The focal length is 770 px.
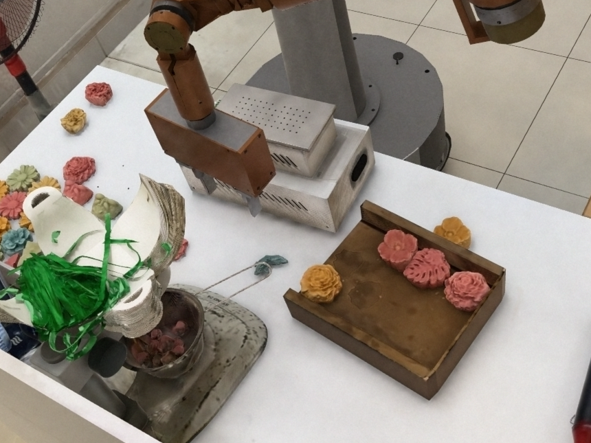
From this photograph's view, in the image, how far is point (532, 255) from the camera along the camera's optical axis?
1.053m

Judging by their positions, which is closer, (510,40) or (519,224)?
(510,40)

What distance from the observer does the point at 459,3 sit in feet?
2.432

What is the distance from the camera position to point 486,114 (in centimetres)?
227.3

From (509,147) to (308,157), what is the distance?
4.124 feet

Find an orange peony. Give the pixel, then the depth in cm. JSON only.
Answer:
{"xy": [320, 283], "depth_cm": 102.7}

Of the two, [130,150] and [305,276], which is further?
[130,150]

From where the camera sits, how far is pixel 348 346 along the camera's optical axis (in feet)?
3.293

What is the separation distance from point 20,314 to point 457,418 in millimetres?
520

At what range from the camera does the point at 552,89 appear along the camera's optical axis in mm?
2282

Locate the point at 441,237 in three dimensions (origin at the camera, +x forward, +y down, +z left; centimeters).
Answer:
(103.1, 2.1, -19.6)

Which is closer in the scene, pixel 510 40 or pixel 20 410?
pixel 510 40

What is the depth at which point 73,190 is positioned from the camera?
4.184ft

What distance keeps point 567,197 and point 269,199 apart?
45.97 inches

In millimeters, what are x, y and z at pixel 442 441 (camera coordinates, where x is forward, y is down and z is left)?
(922, 264, -176)

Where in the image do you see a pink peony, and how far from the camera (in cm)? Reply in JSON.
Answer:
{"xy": [459, 287], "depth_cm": 98.1}

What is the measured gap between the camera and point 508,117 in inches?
88.57

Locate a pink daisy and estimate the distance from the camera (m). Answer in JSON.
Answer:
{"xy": [15, 202], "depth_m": 1.304}

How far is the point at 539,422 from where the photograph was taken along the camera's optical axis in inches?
35.92

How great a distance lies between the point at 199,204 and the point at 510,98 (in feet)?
4.494
